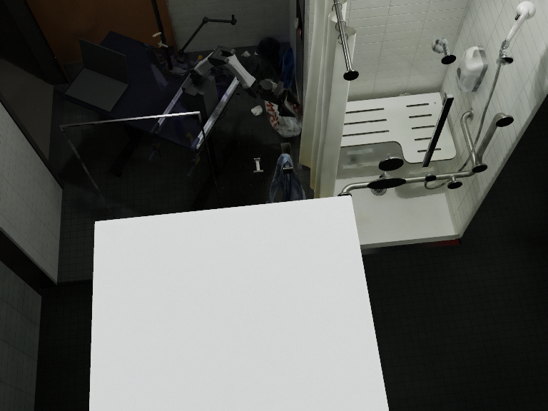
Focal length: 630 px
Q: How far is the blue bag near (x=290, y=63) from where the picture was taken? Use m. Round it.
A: About 4.8 m from the camera.
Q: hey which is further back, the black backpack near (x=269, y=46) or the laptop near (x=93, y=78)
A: The black backpack is the farther one.
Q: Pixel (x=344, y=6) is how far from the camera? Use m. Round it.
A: I'd estimate 2.8 m.
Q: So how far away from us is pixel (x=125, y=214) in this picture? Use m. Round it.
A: 4.5 m from the camera.
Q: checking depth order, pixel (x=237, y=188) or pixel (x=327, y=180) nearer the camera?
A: I'd say pixel (x=327, y=180).
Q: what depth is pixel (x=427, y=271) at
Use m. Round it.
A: I'd estimate 4.3 m.
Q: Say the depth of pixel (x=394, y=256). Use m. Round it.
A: 4.3 m.
